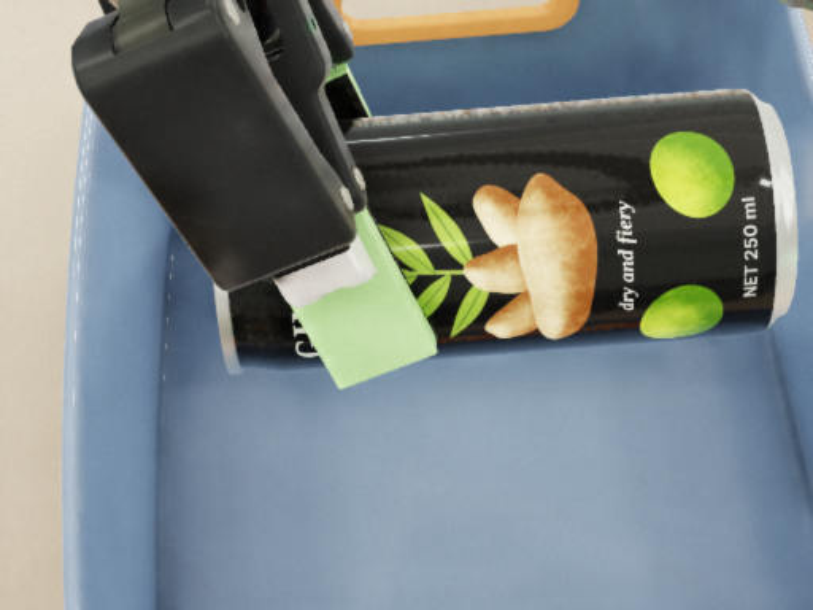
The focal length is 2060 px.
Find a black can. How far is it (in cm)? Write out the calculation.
Pixel: (677, 266)
Edge pixels: (561, 101), (581, 347)
Size in pixels = sqrt((581 - 561)^2 + (347 - 101)^2) = 247 px
Actual size ≈ 5.1 cm
Distance = focal length * actual size / size in pixels = 2060 * 5.1 / 247 = 42.5 cm
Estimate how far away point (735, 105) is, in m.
0.422
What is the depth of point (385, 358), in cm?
41.3
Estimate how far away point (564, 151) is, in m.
0.415
